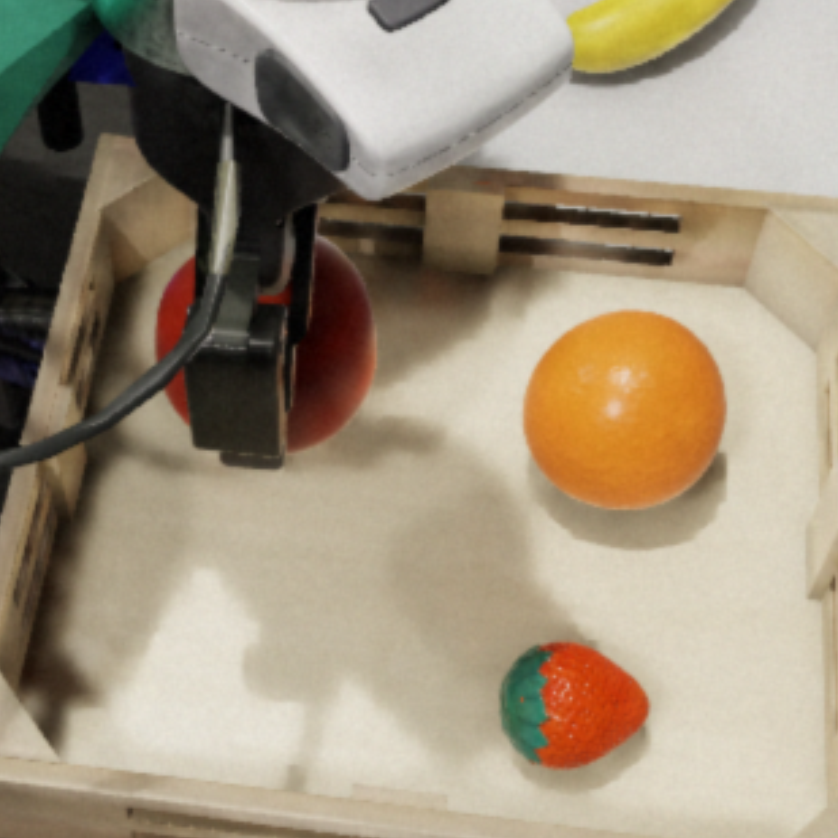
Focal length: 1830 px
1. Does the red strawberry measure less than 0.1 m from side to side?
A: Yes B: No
A
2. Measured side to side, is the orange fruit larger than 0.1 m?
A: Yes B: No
B
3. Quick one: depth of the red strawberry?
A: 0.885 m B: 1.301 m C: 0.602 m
C
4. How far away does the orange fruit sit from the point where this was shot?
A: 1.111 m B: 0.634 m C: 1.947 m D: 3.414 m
B
